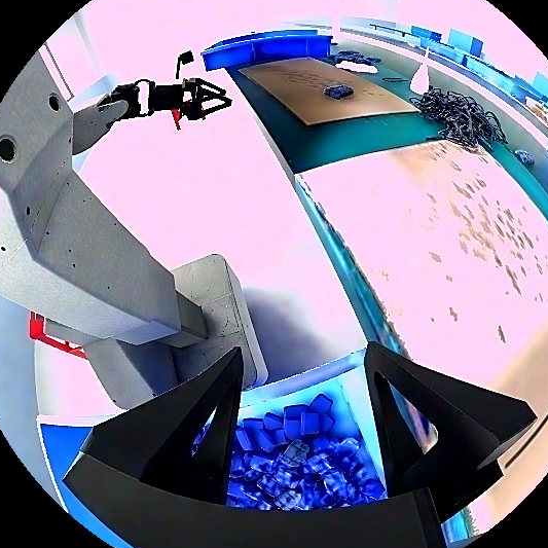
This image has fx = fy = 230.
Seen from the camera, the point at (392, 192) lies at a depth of 7 inches.
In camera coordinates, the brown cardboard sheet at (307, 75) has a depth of 14 inches.
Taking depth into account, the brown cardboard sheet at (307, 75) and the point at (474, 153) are 15 inches apart.
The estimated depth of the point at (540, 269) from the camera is 5 inches.
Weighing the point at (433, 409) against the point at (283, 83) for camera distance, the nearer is the point at (433, 409).
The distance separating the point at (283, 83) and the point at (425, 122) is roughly 11 inches.
